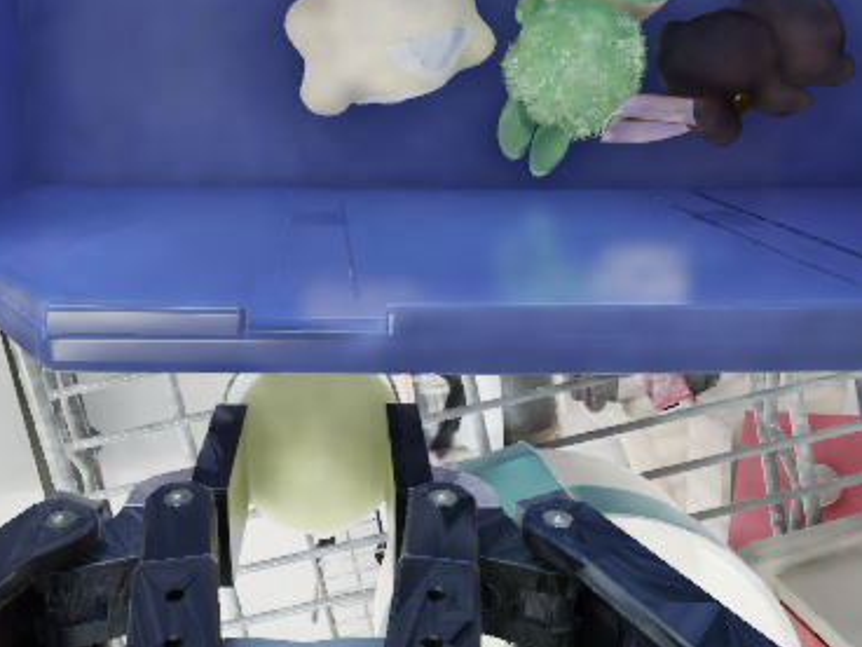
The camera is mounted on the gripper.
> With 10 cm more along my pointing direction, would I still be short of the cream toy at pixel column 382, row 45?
nope
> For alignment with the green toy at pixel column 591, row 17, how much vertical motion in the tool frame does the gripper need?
Offset is 9.9 cm up.
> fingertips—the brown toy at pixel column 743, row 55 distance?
It's 16.3 cm.
